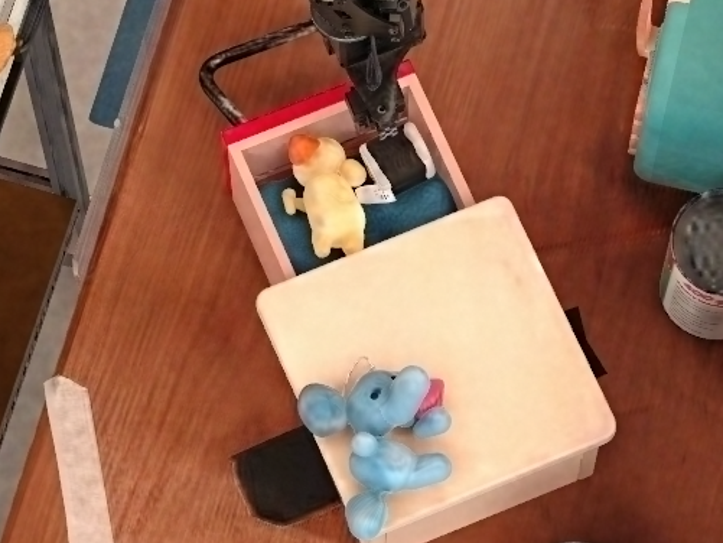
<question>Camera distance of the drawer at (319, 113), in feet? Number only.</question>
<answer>6.6</answer>
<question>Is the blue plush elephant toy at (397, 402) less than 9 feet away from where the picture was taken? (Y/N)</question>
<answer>Y.</answer>
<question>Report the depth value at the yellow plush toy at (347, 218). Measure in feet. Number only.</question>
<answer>6.5</answer>
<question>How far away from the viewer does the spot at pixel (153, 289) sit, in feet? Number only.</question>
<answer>6.7</answer>
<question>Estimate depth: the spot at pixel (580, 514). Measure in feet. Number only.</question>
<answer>6.6</answer>
